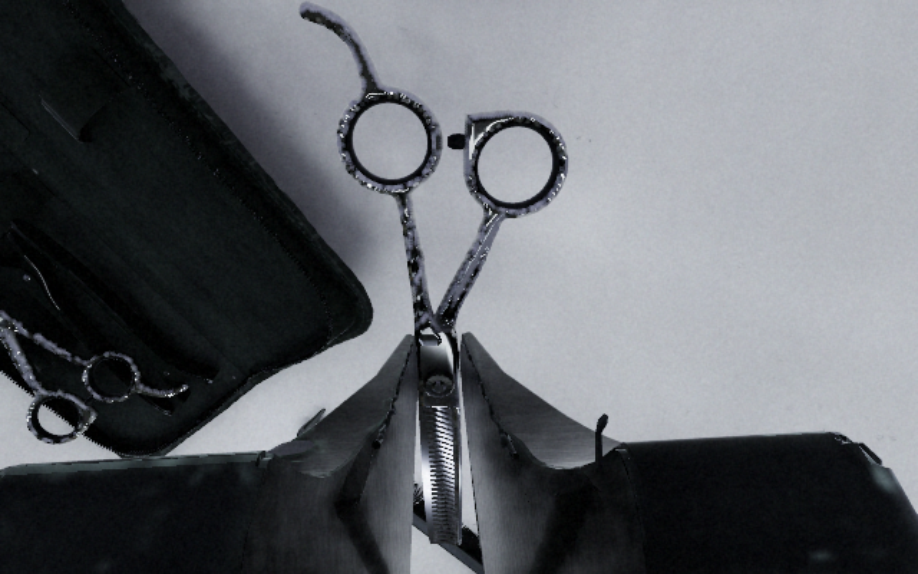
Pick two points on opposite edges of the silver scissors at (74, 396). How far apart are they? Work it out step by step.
True span ≈ 4.6 cm
Edge pixels: (56, 444), (89, 358)
Span in pixels = √((89 - 56)² + (444 - 358)²) = 92 px
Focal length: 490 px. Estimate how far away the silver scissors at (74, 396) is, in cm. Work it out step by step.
Distance from the camera = focal length × true span / span in pixels = 490 × 4.6 / 92 = 24.5 cm
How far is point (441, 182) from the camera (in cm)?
24.0
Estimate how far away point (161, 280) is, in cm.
24.4
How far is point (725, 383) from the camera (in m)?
0.295
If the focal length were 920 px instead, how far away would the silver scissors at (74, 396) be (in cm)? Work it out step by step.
Distance from the camera = focal length × true span / span in pixels = 920 × 4.6 / 92 = 46.0 cm
